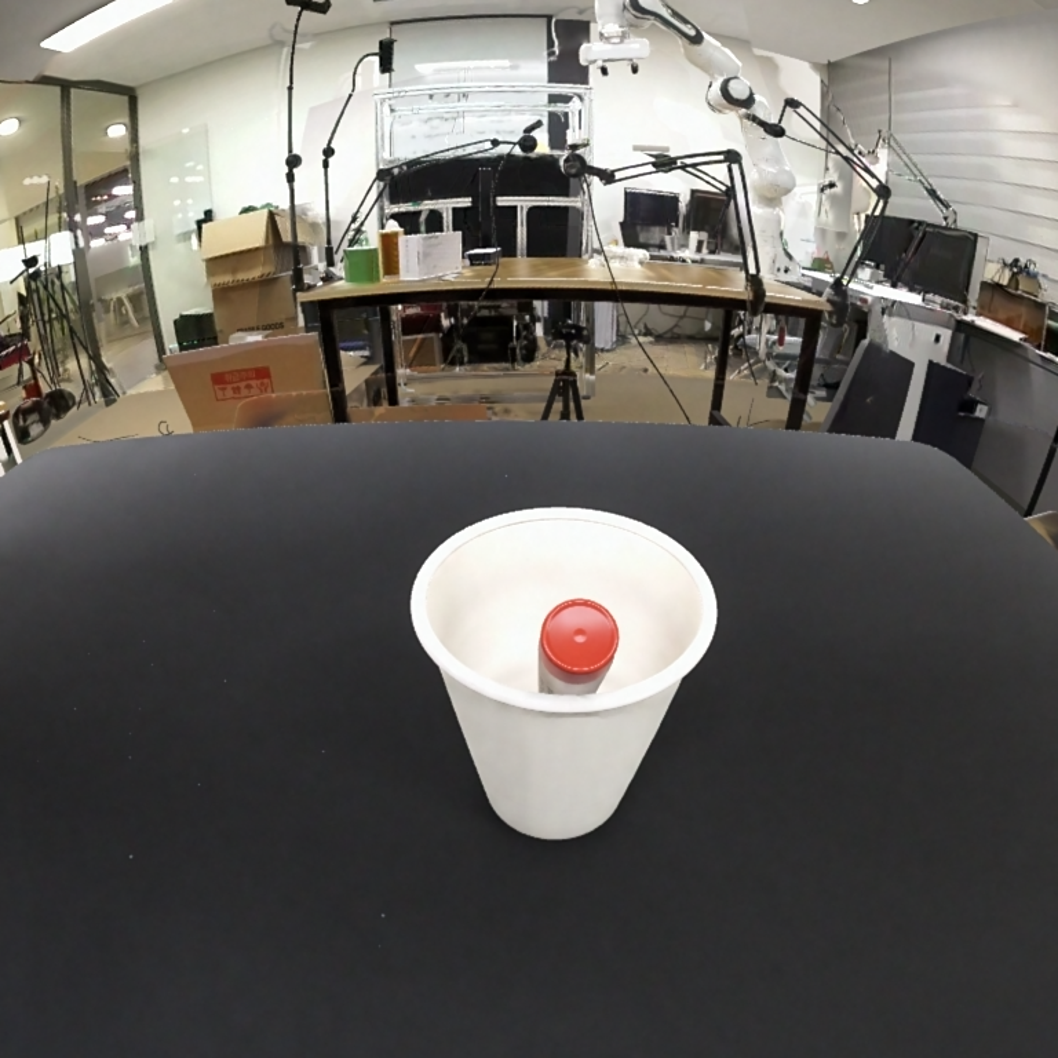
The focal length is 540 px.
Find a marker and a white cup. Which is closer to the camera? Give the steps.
Marker: pixel (569, 626), depth ≈ 10.7 cm
White cup: pixel (502, 575), depth ≈ 19.4 cm
Comparison: 10.7 < 19.4
Closer to the camera: marker
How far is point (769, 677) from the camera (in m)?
0.26
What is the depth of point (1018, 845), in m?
0.14
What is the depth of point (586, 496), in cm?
42.0
